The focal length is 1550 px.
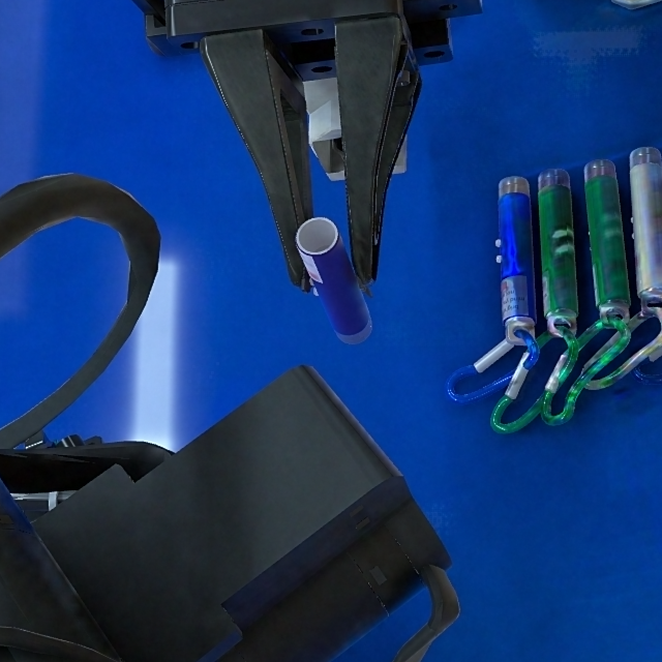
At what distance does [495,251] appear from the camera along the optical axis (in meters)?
0.615

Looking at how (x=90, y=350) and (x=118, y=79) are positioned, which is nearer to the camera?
(x=90, y=350)

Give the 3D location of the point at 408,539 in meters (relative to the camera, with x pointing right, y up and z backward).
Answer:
(0.018, -0.048, -0.360)

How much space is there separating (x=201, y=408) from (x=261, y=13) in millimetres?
207

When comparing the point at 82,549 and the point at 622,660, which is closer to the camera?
the point at 82,549

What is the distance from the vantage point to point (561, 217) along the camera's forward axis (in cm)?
60.2

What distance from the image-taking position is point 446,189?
63.1 centimetres

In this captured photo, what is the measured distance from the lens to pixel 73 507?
1.144ft

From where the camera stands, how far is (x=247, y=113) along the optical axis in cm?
45.3

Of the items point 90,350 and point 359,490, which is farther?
point 90,350

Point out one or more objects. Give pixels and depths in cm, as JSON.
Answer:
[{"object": "purple flashlight body tube", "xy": [327, 274], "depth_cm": 45.5}]

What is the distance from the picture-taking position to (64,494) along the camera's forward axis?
46.3 centimetres

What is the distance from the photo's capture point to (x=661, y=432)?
57.1 centimetres

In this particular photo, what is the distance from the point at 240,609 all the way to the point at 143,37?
0.405m

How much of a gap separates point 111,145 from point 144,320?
0.088m

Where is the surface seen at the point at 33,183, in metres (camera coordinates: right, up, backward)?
(-0.065, 0.032, -0.340)

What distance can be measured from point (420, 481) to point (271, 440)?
0.240 m

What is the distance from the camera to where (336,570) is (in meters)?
0.355
